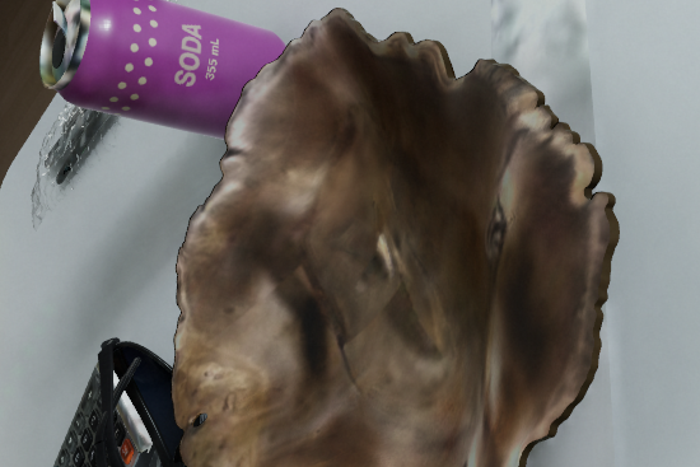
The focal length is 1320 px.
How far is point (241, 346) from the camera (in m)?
0.633
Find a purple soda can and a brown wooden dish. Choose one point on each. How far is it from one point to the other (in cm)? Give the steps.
Purple soda can: at (122, 51), depth ≈ 66.1 cm
Brown wooden dish: at (381, 253), depth ≈ 60.0 cm
Difference across the image ≈ 16.4 cm
Depth difference = 66.1 - 60.0 = 6.1 cm
Distance = √(difference across the image² + depth difference²) = √(16.4² + 6.1²) = 17.5 cm
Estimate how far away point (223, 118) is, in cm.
70.5
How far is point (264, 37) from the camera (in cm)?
71.7
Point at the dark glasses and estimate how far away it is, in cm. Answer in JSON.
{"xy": [150, 391], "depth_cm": 74.0}
